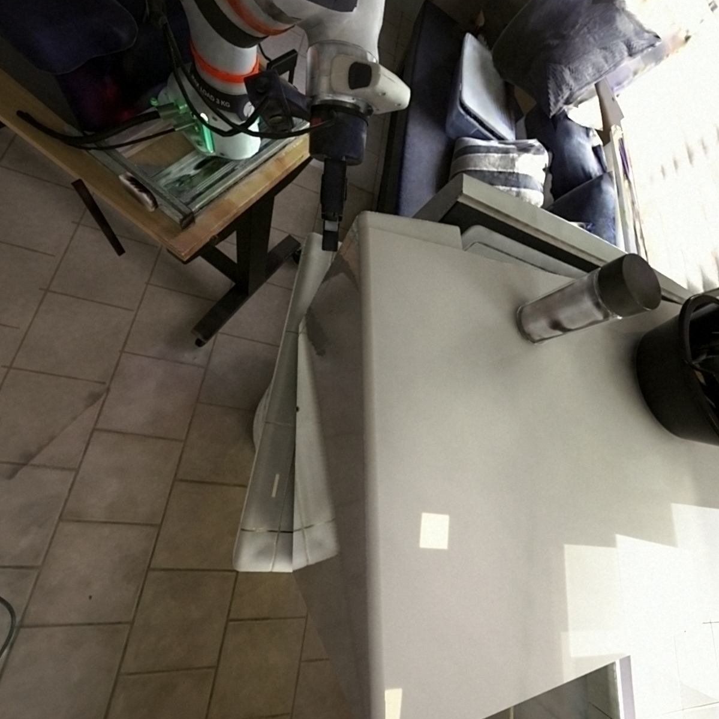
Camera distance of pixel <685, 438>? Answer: 12.8 inches.
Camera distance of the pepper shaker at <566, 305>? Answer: 9.7 inches.
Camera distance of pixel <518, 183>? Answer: 52.6 inches.
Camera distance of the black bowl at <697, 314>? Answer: 13.8 inches.
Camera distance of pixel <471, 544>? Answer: 8.7 inches.
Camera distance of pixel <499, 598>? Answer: 8.6 inches.
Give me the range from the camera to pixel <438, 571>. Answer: 8.2 inches.
